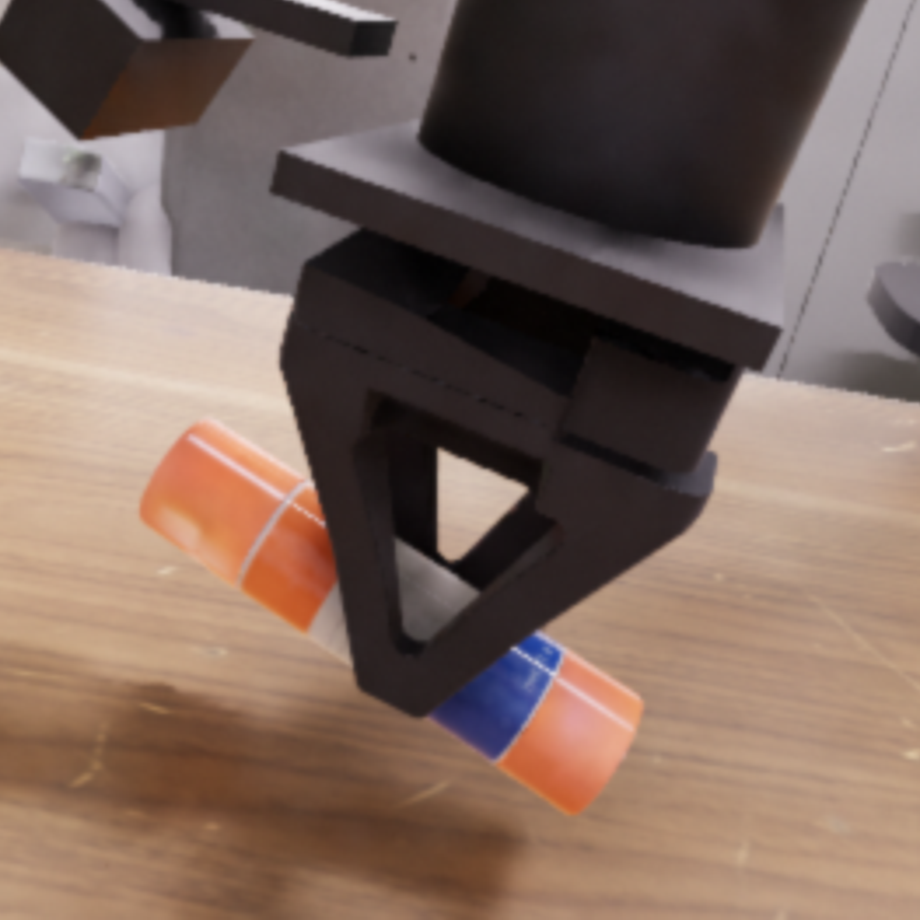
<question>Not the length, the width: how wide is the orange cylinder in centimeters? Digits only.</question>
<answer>2.5</answer>
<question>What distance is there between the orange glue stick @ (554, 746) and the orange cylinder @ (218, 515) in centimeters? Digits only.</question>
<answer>7.7</answer>
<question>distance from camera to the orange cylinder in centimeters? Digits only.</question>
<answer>20.6</answer>
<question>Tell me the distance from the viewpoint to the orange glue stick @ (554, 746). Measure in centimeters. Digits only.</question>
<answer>19.3</answer>
